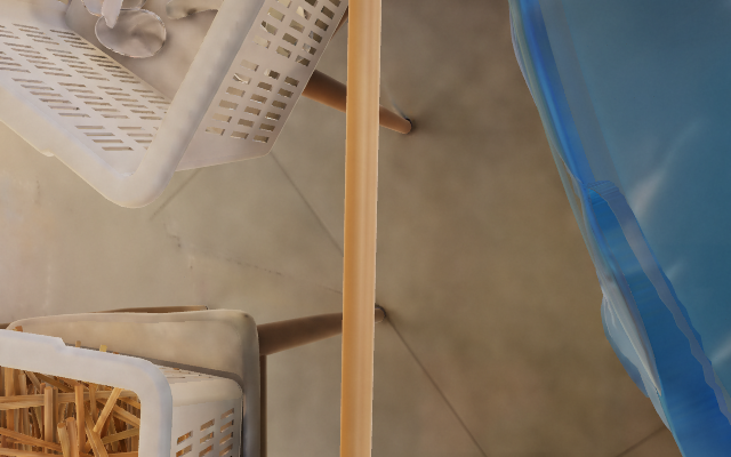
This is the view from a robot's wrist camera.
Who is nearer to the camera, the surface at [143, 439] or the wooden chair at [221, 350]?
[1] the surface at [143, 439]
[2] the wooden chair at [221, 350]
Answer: [1]
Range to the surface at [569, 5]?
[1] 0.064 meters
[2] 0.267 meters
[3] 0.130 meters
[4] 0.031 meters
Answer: [2]
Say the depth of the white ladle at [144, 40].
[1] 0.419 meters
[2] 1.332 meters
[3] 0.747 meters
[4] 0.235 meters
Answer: [3]
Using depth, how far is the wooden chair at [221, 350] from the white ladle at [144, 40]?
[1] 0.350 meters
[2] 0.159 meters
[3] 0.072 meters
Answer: [1]
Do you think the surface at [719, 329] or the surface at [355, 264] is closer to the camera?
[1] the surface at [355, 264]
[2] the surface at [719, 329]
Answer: [1]
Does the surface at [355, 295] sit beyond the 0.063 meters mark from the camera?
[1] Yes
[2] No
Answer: [1]
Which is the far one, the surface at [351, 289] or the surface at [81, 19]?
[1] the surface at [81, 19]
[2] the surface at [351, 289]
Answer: [1]
